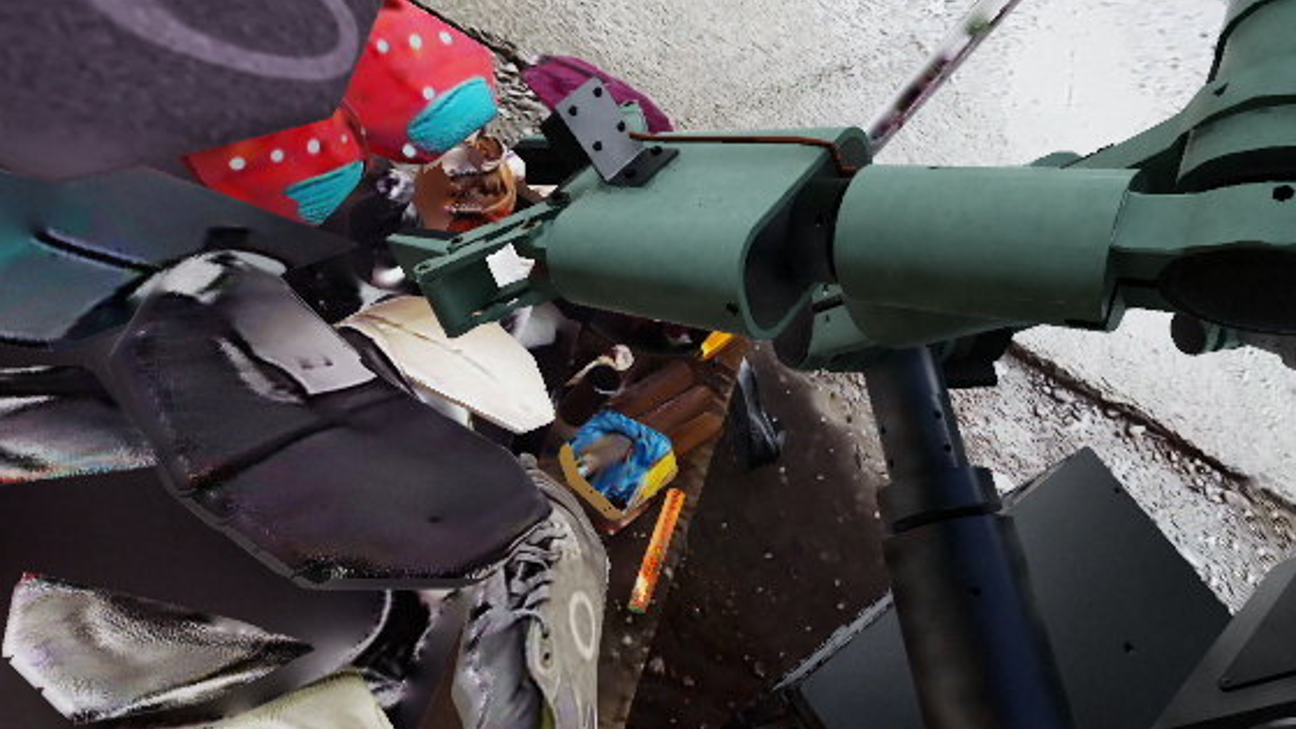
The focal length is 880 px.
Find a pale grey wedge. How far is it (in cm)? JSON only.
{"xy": [49, 637], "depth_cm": 43.0}
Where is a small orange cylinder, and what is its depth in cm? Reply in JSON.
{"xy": [644, 579], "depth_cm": 66.9}
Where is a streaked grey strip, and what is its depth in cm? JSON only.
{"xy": [52, 408], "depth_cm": 45.0}
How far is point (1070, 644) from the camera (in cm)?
87.2
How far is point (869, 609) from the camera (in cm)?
92.5
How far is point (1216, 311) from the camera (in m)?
0.24
